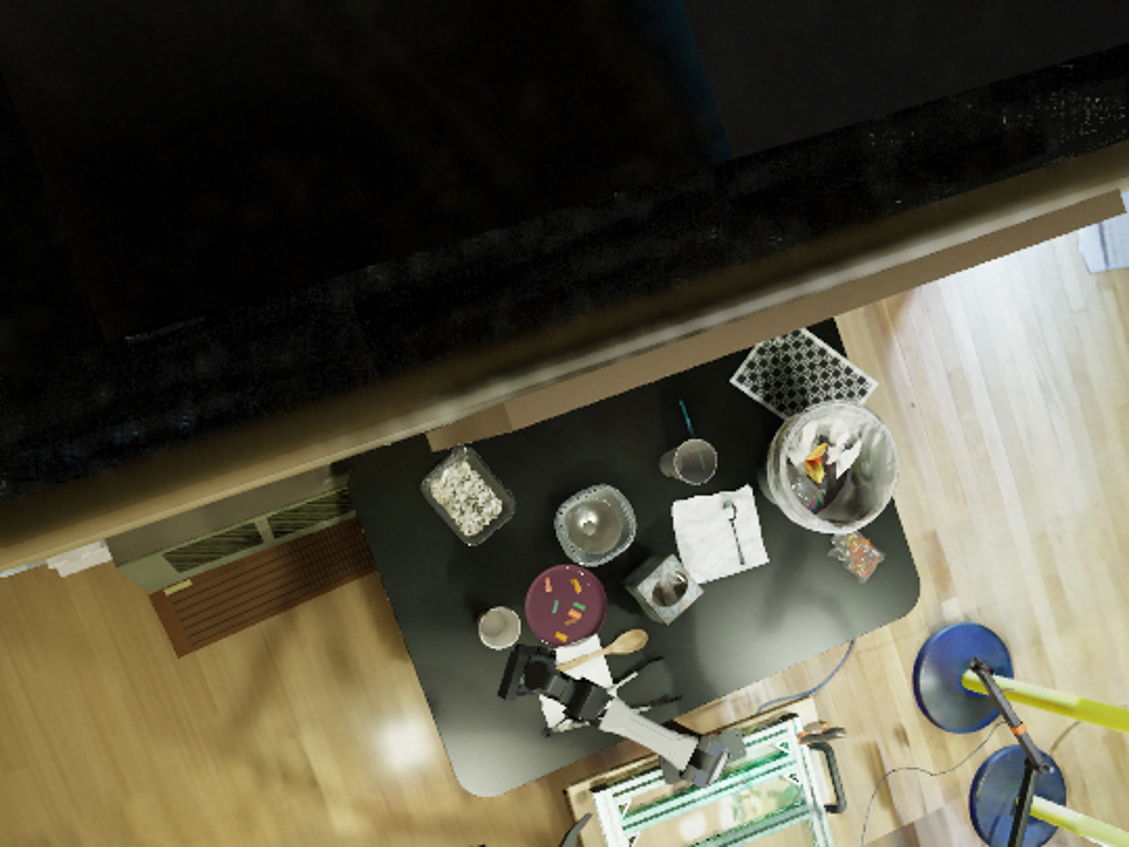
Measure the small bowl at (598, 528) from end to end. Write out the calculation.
True size ~ 12.0 cm
Edge pixels: (593, 500), (593, 554)
Size in the image = 554 - 500 = 54 px
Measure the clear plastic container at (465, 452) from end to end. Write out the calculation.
True size ~ 18.8 cm
Edge pixels: (439, 462), (497, 529)
Size in the image = sqrt((497 - 439)**2 + (529 - 462)**2) = 89 px
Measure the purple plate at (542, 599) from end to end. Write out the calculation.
True size ~ 18.5 cm
Edge pixels: (565, 564), (565, 647)
Size in the image = 647 - 564 = 83 px
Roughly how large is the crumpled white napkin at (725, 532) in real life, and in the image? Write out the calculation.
True size ~ 20.1 cm
Edge pixels: (677, 544), (758, 525)
Size in the image = sqrt((758 - 677)**2 + (544 - 525)**2) = 83 px
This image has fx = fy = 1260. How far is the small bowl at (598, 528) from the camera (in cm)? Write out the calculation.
Depth = focal length * true size / size in the image = 1260 * 12.0 / 54 = 280.0 cm
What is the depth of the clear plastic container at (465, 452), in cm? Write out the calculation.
Depth = focal length * true size / size in the image = 1260 * 18.8 / 89 = 266.2 cm
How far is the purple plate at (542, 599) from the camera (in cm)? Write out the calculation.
Depth = focal length * true size / size in the image = 1260 * 18.5 / 83 = 280.8 cm
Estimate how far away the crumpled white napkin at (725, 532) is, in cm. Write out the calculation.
Depth = focal length * true size / size in the image = 1260 * 20.1 / 83 = 305.1 cm
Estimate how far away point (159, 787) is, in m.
3.239
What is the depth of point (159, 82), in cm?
323.4
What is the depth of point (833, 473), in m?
2.863
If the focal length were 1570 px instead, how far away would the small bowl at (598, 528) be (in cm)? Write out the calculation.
Depth = focal length * true size / size in the image = 1570 * 12.0 / 54 = 348.9 cm
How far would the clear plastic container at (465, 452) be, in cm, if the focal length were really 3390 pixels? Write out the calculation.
Depth = focal length * true size / size in the image = 3390 * 18.8 / 89 = 716.1 cm
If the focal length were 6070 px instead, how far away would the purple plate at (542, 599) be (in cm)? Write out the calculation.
Depth = focal length * true size / size in the image = 6070 * 18.5 / 83 = 1353.0 cm
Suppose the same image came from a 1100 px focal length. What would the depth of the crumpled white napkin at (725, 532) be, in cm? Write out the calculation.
Depth = focal length * true size / size in the image = 1100 * 20.1 / 83 = 266.4 cm
